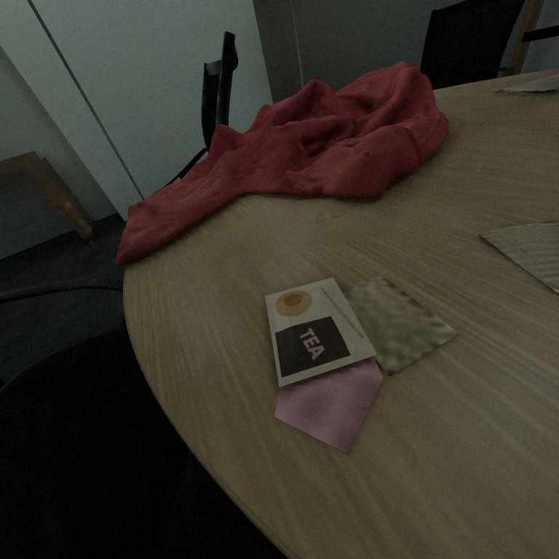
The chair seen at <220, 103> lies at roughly 23 in from the camera.
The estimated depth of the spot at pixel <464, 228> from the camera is 7 in.
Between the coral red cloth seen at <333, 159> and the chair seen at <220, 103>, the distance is 19 in.
